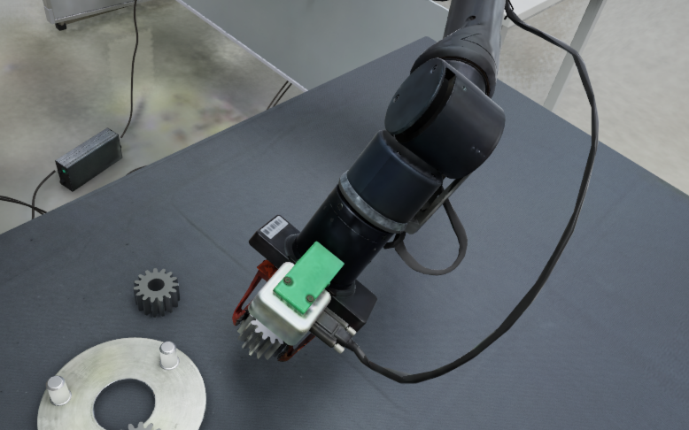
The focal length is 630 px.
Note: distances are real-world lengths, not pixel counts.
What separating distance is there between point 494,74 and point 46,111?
2063 mm

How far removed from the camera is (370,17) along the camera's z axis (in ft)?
4.824

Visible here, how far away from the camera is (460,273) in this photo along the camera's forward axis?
713mm

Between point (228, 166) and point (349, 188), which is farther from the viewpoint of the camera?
point (228, 166)

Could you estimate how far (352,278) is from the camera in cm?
47.9

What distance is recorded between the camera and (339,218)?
1.486 feet

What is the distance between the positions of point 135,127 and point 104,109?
14.4 cm

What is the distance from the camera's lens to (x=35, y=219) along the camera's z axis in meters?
0.684

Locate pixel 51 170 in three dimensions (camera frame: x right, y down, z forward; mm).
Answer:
(-905, -137, 1980)

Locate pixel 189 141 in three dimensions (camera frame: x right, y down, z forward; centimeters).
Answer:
(-52.7, -25.0, 216.4)

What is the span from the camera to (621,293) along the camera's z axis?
72.5cm

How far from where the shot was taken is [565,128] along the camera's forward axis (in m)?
0.945

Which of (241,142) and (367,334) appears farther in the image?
(241,142)

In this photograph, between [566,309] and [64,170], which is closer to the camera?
[566,309]

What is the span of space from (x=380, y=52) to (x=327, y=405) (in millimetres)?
1083

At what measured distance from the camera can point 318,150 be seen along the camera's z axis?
82.9 cm

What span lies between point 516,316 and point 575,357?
1.279 ft
